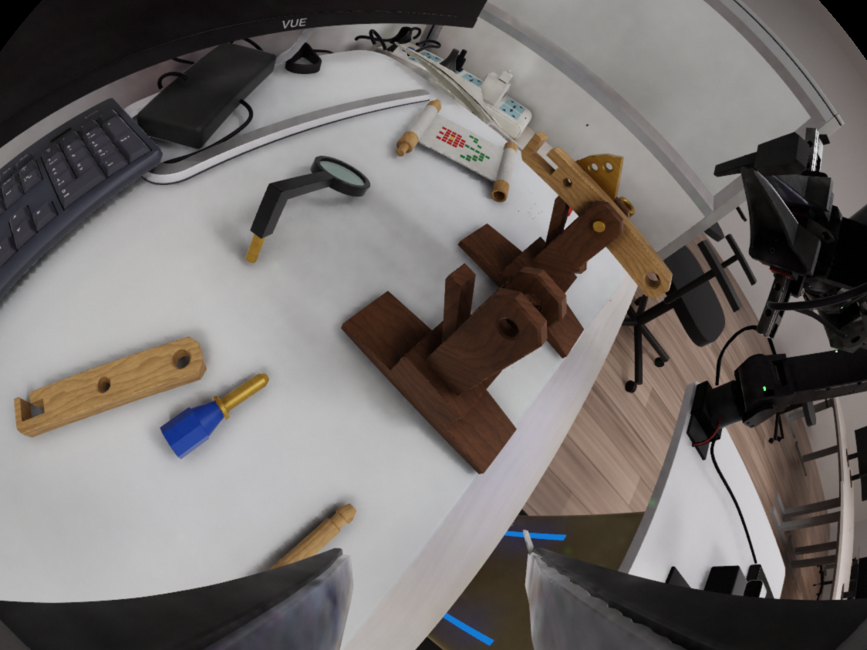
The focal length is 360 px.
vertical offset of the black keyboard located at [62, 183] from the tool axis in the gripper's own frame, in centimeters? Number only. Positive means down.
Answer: -16.7
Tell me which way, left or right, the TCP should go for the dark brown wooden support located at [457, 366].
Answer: right
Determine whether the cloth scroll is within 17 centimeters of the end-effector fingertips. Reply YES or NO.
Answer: NO
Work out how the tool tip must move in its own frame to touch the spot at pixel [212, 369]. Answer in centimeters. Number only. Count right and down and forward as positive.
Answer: (-12.3, -4.3, 11.6)
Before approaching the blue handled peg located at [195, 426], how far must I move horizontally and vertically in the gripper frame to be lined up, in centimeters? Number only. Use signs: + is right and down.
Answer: (-11.5, -1.5)
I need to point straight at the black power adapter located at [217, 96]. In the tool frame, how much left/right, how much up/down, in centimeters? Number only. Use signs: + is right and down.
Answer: (-17.9, -26.9)
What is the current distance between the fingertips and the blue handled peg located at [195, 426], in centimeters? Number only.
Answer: 14.6
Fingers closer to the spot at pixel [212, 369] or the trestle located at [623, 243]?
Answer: spot at pixel [212, 369]
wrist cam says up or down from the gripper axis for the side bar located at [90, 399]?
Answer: up
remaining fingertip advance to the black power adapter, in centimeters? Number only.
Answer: 13.5
